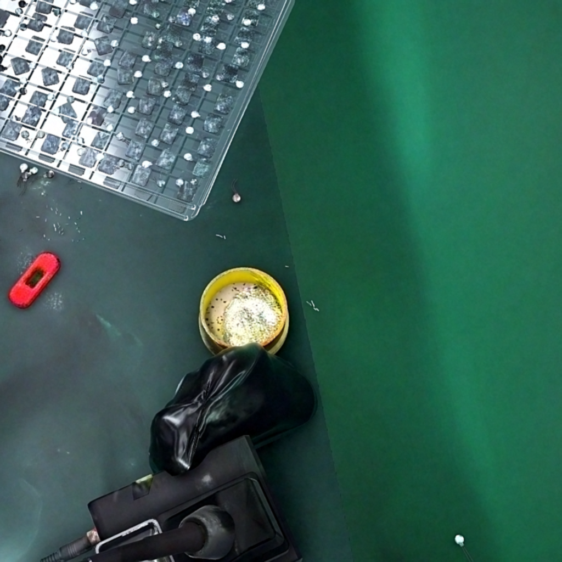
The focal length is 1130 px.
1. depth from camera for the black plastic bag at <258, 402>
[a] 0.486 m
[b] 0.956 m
[b]
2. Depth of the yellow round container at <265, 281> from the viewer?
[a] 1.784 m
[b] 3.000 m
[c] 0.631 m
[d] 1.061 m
[d]
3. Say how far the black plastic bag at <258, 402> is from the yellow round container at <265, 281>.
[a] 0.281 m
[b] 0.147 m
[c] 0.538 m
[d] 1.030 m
[b]
